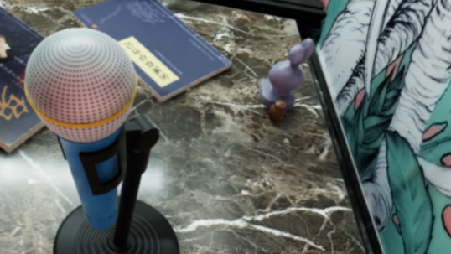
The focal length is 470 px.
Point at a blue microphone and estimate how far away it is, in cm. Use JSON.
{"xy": [73, 74], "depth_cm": 19.8}
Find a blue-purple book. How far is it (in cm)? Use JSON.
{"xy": [158, 40], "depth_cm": 62.2}
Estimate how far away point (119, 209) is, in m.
0.364
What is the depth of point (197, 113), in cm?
56.7
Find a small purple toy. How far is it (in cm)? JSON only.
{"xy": [279, 80], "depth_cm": 57.4}
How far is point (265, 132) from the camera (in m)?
0.575
